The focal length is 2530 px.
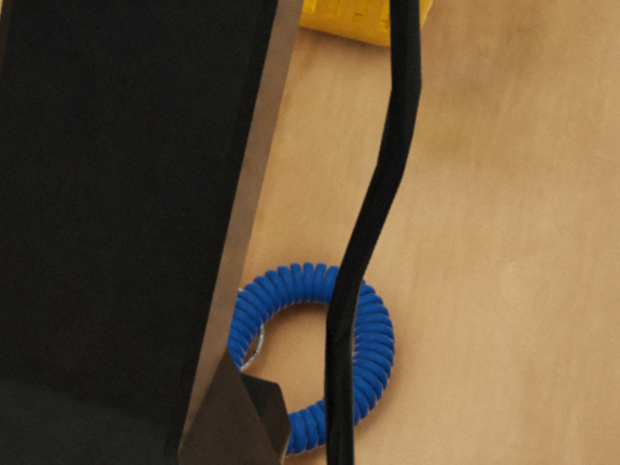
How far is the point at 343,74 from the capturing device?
0.684 m

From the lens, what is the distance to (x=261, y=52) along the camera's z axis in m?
0.355

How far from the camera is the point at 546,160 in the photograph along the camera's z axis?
2.216 ft

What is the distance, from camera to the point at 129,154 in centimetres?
36.6

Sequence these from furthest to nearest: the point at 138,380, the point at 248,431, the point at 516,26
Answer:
the point at 516,26 > the point at 248,431 > the point at 138,380

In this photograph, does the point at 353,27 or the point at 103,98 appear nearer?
the point at 103,98

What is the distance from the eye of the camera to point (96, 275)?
377 mm

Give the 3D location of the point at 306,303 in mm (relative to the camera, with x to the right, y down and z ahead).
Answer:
(-1, 18, 644)

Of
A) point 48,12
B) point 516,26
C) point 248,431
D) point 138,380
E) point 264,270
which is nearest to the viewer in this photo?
point 48,12

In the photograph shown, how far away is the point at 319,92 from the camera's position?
26.79 inches

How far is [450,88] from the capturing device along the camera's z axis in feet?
2.248

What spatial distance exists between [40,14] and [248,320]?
27.6 centimetres

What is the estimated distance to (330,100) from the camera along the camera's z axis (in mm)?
679

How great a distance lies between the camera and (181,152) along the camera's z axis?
14.32 inches

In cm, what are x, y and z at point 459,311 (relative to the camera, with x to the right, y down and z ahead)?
(3.8, 2.0, 64.7)

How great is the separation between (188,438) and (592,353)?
0.866 feet

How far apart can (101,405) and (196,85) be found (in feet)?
0.191

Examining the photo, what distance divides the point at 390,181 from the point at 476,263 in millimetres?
242

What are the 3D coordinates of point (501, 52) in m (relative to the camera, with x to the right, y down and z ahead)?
(0.053, -0.050, 0.694)

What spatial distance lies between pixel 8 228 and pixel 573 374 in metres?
0.289

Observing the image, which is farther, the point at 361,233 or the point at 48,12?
the point at 361,233

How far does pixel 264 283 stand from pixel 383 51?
0.090 m

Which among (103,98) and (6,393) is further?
(6,393)
